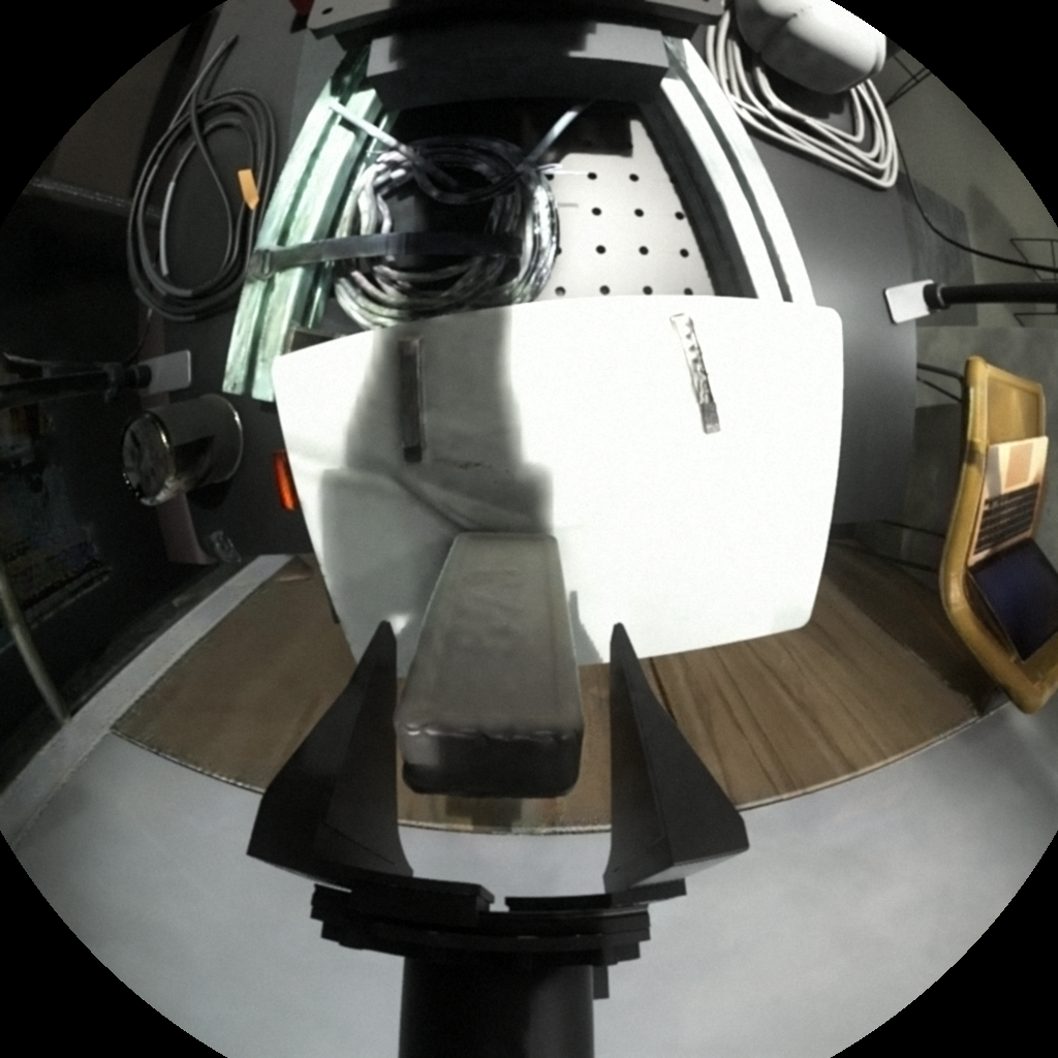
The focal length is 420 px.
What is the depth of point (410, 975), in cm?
6.4
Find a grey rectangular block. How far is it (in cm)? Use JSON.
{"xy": [481, 708], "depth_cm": 10.2}
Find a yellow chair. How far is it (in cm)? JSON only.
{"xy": [984, 429], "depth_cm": 33.8}
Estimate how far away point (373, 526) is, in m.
0.208
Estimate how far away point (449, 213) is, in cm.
19.1
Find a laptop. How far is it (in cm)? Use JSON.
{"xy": [1003, 533], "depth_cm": 40.6}
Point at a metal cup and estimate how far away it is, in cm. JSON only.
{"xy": [174, 439], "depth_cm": 17.8}
